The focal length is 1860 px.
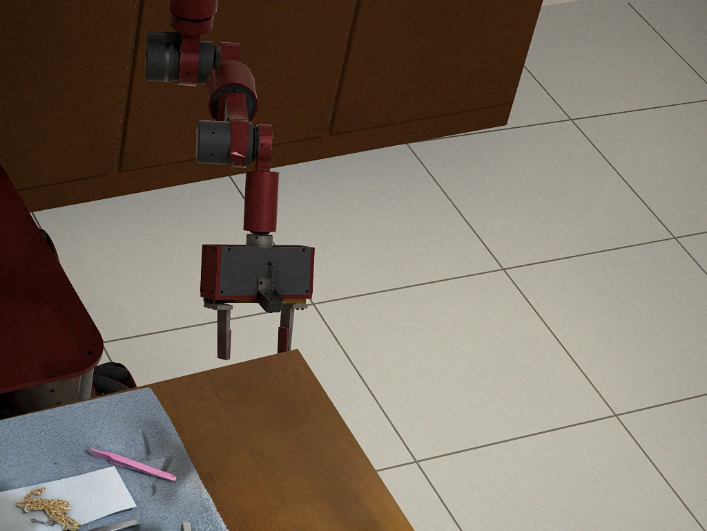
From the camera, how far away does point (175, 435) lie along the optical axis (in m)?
2.280

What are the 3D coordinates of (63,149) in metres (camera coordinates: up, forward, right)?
(0.227, 3.644, -0.569)

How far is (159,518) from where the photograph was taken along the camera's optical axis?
7.114ft

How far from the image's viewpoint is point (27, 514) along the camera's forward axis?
7.005ft

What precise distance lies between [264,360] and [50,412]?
304 millimetres

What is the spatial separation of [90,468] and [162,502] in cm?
9.8

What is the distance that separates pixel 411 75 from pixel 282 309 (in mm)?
1454

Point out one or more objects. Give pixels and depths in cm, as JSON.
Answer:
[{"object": "white paper strip", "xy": [81, 497], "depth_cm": 216.7}, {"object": "pink tweezers", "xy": [129, 462], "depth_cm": 221.9}, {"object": "thick gold chain", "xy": [52, 505], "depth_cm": 214.3}]

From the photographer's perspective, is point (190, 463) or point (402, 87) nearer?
point (190, 463)

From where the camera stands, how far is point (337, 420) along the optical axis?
2364 mm

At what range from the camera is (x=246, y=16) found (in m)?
3.660

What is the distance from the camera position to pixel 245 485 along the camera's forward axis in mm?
2247

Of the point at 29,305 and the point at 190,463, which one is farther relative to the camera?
the point at 29,305

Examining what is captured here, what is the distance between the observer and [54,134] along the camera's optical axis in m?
3.608

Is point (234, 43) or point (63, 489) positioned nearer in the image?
point (63, 489)

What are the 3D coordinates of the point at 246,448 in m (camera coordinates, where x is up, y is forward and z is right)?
(-0.226, 2.296, -0.132)

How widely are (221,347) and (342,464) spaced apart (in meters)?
0.353

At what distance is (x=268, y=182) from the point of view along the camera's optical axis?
257.7cm
